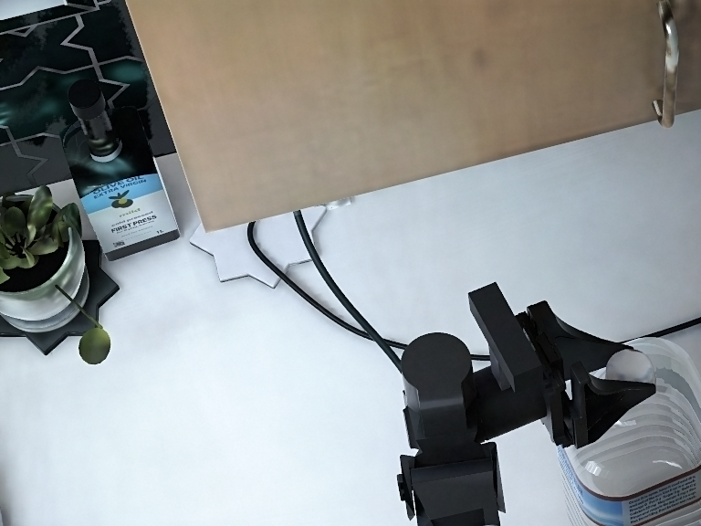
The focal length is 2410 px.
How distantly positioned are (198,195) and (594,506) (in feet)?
1.536

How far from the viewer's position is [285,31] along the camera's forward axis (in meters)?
1.771

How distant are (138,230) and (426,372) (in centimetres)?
61.6

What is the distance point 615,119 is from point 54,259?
0.643m

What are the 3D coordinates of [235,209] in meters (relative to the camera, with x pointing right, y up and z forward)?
(-0.096, 0.044, 2.007)

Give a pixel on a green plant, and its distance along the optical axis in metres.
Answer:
(38, 279), 2.380 metres

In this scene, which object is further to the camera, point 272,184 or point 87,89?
point 87,89

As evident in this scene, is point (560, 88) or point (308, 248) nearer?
point (560, 88)

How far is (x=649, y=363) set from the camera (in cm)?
205.5

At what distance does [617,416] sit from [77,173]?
0.629 meters

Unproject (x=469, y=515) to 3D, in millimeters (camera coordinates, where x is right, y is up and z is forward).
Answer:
(96, -203, 1936)

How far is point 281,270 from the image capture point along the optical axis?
2.477m

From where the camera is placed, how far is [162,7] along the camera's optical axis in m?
1.703

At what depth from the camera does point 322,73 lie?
1.839 m

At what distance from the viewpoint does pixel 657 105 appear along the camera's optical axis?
6.570ft

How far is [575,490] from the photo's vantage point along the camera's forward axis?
2173 mm

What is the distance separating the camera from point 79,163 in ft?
7.774

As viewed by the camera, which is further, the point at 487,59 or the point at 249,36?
the point at 487,59
